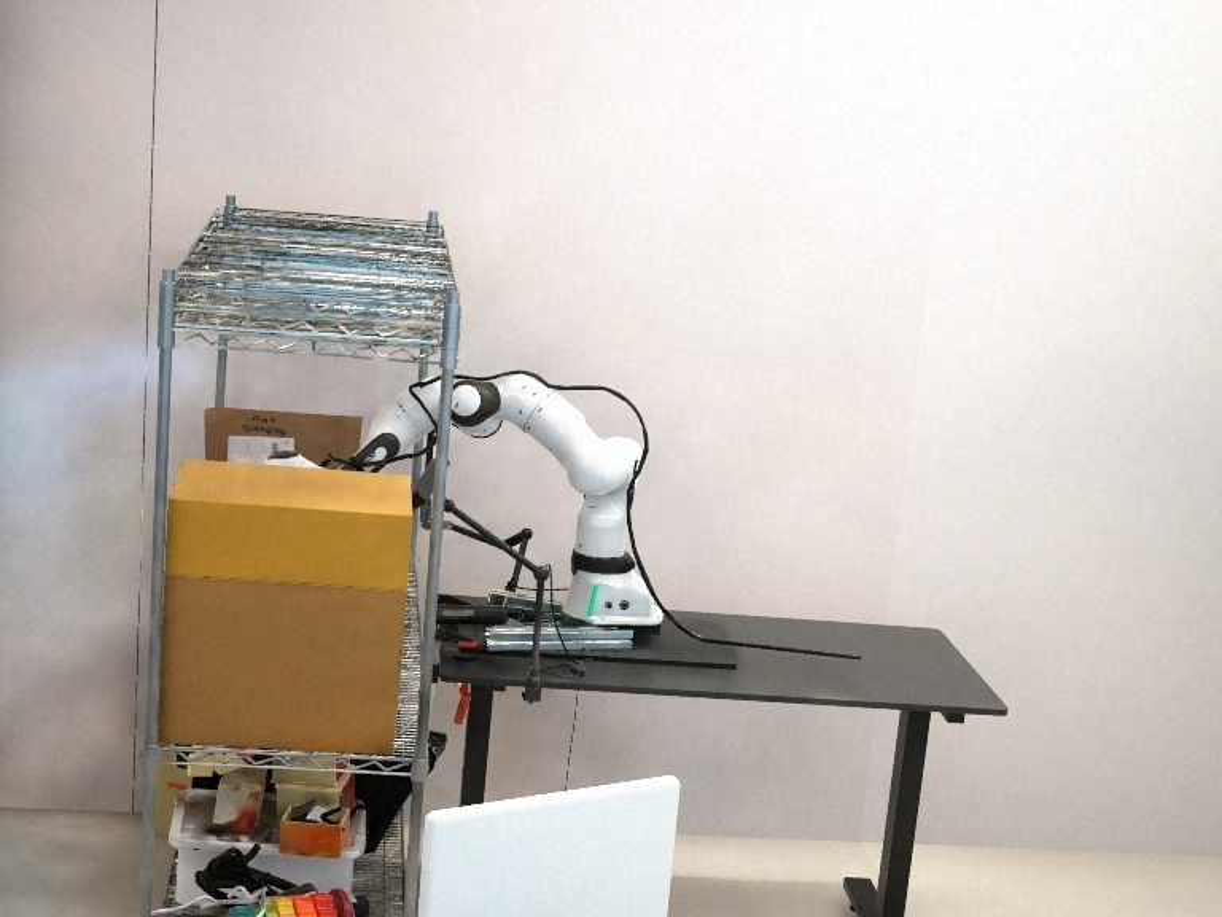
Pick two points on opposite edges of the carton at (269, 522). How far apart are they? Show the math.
True span ≈ 44.8 cm
Opposite edges: (167, 516), (412, 532)
Span in pixels = √((412 − 167)² + (532 − 516)²) = 246 px
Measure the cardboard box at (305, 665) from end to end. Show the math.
True span ≈ 44.5 cm
Opposite edges: (160, 658), (400, 671)
Span in pixels = √((400 − 160)² + (671 − 658)²) = 240 px
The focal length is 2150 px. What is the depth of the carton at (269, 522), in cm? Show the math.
Distance = focal length × true span / span in pixels = 2150 × 44.8 / 246 = 391.5 cm
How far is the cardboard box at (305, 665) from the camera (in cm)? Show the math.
Distance = focal length × true span / span in pixels = 2150 × 44.5 / 240 = 398.6 cm
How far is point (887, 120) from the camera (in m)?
5.339
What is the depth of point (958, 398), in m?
5.516
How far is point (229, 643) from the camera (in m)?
4.008
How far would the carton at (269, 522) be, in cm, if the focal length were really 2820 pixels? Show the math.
Distance = focal length × true span / span in pixels = 2820 × 44.8 / 246 = 513.6 cm
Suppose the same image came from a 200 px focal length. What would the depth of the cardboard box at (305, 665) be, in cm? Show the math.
Distance = focal length × true span / span in pixels = 200 × 44.5 / 240 = 37.1 cm
